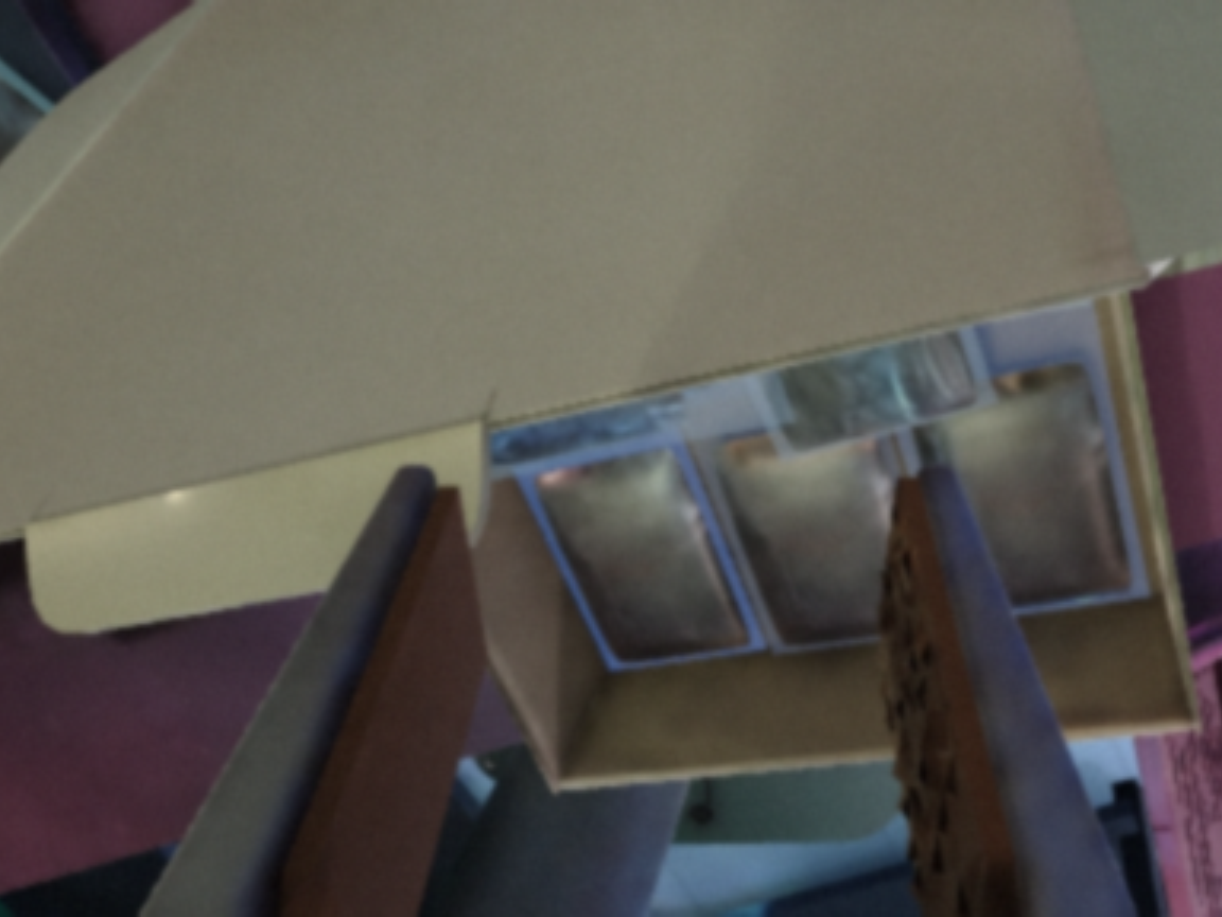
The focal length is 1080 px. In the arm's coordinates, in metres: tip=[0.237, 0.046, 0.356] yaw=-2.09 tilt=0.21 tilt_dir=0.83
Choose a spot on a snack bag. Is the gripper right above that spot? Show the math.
Snack bag: at (599, 526)
Going straight down, the gripper lands at: (902, 37)
Gap right in the picture: about -0.131 m
Gap up in the picture: about -0.232 m
Picture right, in the arm's axes = (cos(yaw), sin(yaw)) = (cos(-2.09), sin(-2.09)) = (-0.496, -0.868)
Picture up, in the arm's axes = (-sin(yaw), cos(yaw)) = (0.868, -0.496)
Move = gap right * picture right + gap up * picture up = -0.131 * (-0.496, -0.868) + (-0.232) * (0.868, -0.496) = (-0.136, 0.229) m
Goal = tip + move = (0.237, 0.046) + (-0.136, 0.229) = (0.101, 0.275) m
Length of the move = sqrt((-0.136)^2 + 0.229^2) = 0.266 m
Lined up (within 0.02 m)? 0.266 >= 0.02, so no
